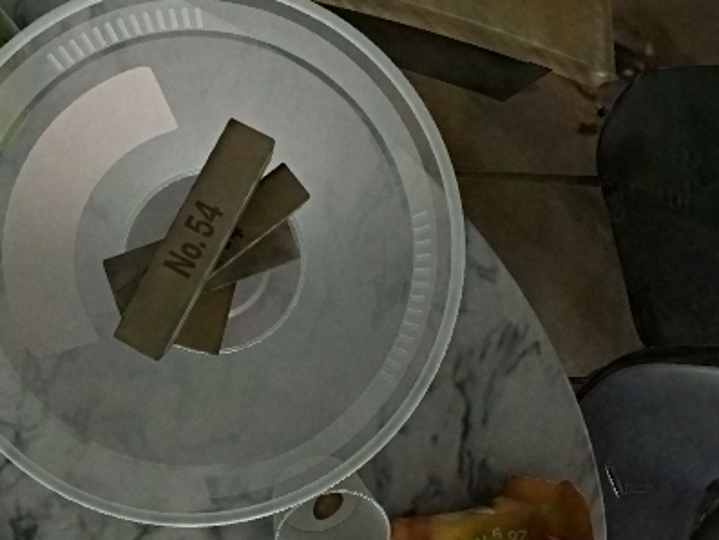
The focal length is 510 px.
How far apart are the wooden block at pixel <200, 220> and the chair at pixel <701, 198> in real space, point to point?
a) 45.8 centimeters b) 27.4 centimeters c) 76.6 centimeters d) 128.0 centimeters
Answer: c) 76.6 centimeters
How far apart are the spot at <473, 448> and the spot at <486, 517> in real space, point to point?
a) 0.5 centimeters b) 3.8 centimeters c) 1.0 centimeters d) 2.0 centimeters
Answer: b) 3.8 centimeters
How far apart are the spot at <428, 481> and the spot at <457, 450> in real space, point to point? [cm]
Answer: 2.1 centimeters
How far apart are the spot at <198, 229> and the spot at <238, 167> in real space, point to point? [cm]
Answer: 2.1 centimeters
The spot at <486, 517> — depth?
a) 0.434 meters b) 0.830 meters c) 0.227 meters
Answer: c) 0.227 meters
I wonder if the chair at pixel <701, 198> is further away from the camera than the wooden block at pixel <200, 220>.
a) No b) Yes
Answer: b) Yes
